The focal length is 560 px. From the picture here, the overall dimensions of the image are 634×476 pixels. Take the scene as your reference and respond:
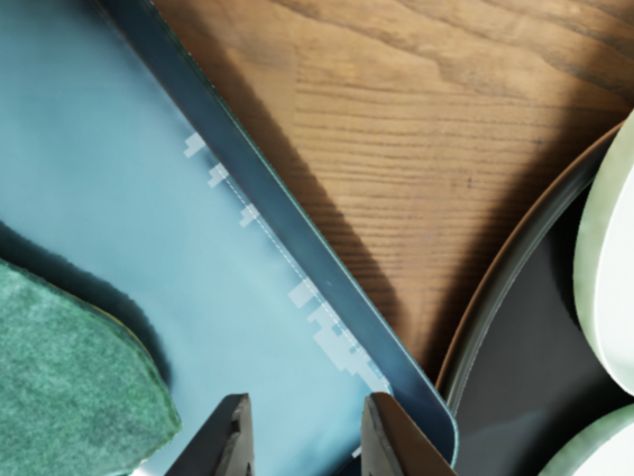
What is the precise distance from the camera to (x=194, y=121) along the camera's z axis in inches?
6.77

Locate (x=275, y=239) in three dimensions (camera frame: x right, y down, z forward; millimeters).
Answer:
(-15, 1, 195)

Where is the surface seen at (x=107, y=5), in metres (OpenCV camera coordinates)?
(-0.059, -0.065, 0.154)

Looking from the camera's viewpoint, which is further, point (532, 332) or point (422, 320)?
point (532, 332)

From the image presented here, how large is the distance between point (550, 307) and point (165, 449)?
179 mm

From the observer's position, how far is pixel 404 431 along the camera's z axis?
0.255 ft

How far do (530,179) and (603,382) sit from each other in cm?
11.6

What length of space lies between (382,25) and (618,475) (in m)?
0.259

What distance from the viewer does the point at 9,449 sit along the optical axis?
158 mm

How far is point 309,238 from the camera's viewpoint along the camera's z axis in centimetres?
17.0

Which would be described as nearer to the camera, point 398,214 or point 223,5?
point 223,5

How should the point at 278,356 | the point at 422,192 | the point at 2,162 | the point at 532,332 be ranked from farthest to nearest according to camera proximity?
the point at 532,332, the point at 422,192, the point at 278,356, the point at 2,162

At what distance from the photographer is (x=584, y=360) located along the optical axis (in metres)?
0.275

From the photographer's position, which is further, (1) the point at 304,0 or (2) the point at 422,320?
(2) the point at 422,320

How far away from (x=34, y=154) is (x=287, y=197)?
7.7cm

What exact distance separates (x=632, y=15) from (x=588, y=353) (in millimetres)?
157

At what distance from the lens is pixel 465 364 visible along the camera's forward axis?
220 millimetres

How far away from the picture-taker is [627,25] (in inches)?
9.85

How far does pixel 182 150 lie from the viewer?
0.585 ft

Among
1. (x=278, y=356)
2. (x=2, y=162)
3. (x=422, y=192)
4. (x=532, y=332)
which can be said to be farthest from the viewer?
(x=532, y=332)

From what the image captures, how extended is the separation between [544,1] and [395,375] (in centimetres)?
16.4

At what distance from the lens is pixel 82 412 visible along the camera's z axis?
164 mm

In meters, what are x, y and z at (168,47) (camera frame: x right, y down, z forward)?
(-0.038, -0.049, 0.143)
